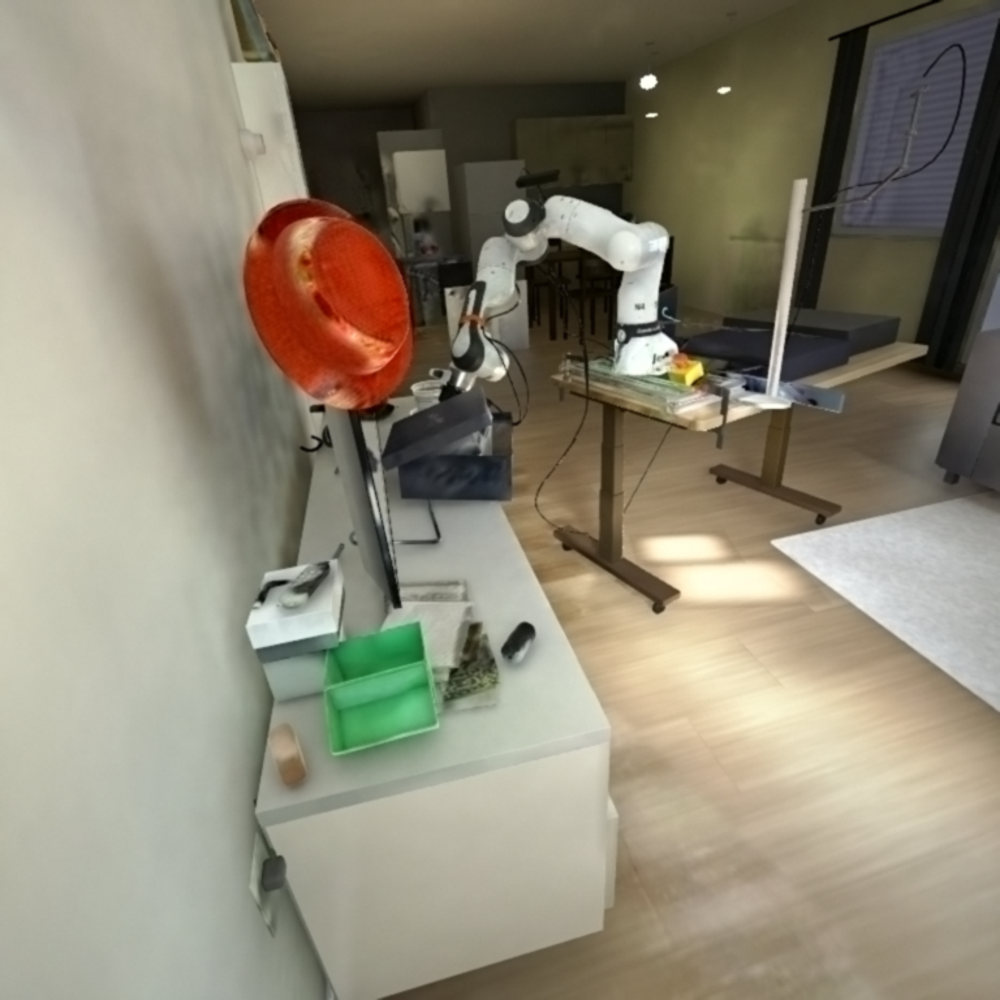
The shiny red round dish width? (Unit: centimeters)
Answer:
Looks like 19 centimeters.
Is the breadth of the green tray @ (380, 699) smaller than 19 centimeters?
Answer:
yes
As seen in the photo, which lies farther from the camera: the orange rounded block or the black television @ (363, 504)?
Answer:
My answer is the black television.
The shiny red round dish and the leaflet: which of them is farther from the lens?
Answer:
Probably the leaflet.
